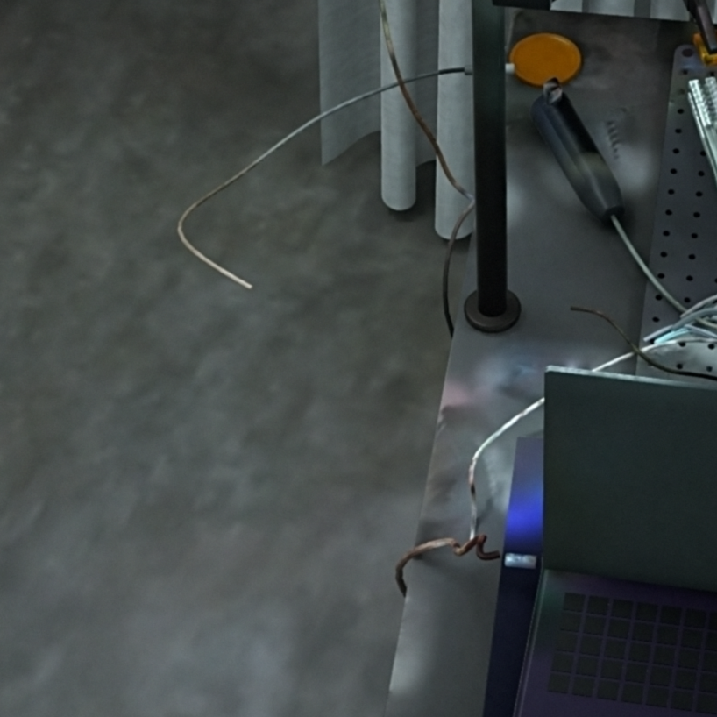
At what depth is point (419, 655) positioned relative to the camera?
2.583 meters

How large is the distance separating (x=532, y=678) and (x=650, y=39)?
0.833m

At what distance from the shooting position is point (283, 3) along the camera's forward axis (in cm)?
422.7

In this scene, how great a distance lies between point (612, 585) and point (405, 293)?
1489 mm

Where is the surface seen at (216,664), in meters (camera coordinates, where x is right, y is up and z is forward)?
(-0.162, -0.351, 3.594)

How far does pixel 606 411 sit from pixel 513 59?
2.486ft

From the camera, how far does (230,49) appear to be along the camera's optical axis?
418.0 cm

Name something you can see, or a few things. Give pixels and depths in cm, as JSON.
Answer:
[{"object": "dark cylinder", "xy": [557, 120], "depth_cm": 289.6}, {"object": "round orange lid", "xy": [542, 60], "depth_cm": 299.2}]

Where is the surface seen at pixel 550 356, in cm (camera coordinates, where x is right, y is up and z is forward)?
(17.0, 0.2, 277.3)

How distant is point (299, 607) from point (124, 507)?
256 mm

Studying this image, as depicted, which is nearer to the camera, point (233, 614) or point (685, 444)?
point (685, 444)

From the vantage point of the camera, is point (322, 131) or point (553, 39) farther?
point (322, 131)

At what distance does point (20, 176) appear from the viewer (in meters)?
4.058

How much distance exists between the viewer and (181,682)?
358.1cm

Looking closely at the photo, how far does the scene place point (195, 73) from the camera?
415.6cm

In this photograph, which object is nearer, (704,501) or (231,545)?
(704,501)

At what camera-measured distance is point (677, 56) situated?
117.02 inches

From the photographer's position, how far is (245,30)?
4200 millimetres
